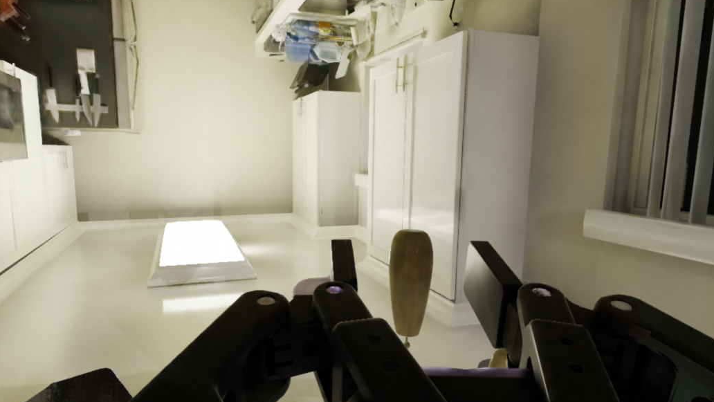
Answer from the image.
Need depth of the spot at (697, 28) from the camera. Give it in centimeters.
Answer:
130.1 centimeters
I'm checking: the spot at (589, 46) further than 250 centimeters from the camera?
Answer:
No
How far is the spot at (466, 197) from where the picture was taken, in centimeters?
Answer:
170.2 centimeters
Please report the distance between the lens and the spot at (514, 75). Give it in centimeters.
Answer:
171.6 centimeters
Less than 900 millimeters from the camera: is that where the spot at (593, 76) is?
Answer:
No
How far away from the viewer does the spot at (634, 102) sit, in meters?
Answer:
1.493 meters
